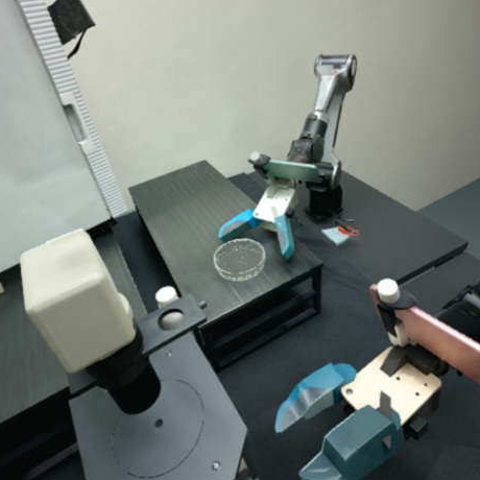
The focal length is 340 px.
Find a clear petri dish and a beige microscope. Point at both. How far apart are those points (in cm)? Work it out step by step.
Clear petri dish: pixel (252, 258), depth ≈ 65.3 cm
Beige microscope: pixel (136, 426), depth ≈ 40.8 cm
Gap in the image plane ≈ 22.0 cm
Depth gap = 65.3 − 40.8 = 24.5 cm
Total distance = √(gap in the image plane² + depth gap²) = √(22.0² + 24.5²) = 32.9 cm
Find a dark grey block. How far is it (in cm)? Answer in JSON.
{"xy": [74, 19], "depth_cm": 59.1}
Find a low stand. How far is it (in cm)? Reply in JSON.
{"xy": [161, 202], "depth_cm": 90.4}
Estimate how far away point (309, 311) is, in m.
0.73
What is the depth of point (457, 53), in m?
1.68
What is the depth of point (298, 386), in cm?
37.5
